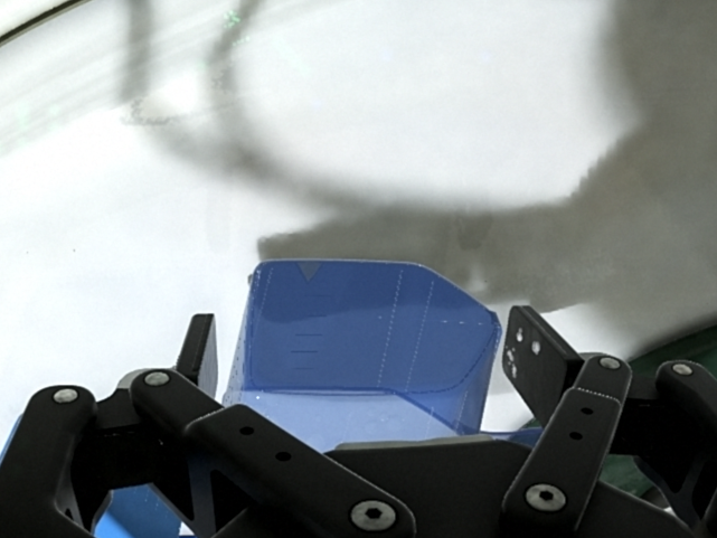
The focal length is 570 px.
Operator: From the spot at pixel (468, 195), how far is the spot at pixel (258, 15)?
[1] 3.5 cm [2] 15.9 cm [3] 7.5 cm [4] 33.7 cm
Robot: [3]
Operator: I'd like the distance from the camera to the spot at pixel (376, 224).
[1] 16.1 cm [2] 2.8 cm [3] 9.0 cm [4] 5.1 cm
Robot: [1]
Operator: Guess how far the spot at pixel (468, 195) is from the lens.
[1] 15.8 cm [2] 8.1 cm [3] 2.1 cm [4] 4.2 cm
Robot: [1]
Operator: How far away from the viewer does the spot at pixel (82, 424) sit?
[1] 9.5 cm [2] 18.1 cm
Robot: [1]
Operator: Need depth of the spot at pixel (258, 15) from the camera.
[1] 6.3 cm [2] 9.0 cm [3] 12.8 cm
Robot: [3]
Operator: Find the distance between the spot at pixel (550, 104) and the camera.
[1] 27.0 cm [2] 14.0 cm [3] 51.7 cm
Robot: [2]
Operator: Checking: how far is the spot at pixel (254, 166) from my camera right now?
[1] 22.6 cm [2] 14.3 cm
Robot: [2]
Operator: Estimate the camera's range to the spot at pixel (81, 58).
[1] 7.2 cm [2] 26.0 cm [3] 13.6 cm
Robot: [3]
